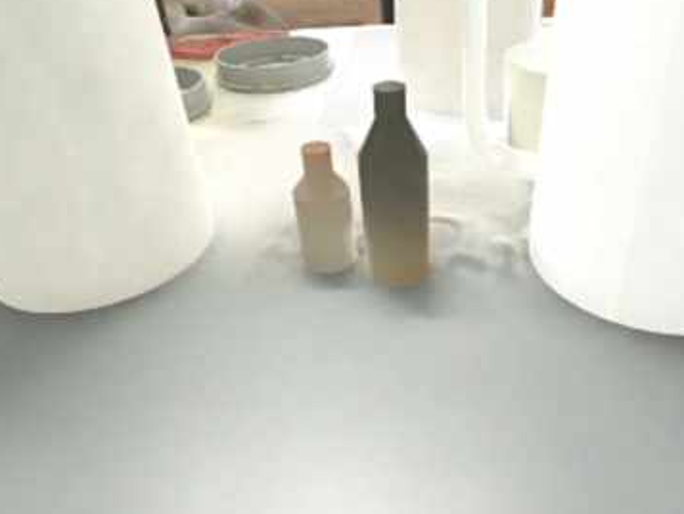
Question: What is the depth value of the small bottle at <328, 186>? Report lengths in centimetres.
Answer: 30.3 centimetres

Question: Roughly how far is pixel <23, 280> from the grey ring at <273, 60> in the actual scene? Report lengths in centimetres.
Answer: 43.7 centimetres

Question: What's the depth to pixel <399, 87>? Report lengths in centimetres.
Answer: 26.3 centimetres

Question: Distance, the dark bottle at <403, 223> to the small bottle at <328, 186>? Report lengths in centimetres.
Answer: 4.6 centimetres

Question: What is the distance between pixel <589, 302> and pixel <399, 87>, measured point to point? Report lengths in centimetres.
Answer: 13.9 centimetres

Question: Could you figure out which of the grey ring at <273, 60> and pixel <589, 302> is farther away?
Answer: the grey ring at <273, 60>

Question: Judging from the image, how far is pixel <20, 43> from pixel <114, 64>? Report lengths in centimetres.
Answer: 3.8 centimetres

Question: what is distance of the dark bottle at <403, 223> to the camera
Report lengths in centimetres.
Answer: 28.8 centimetres

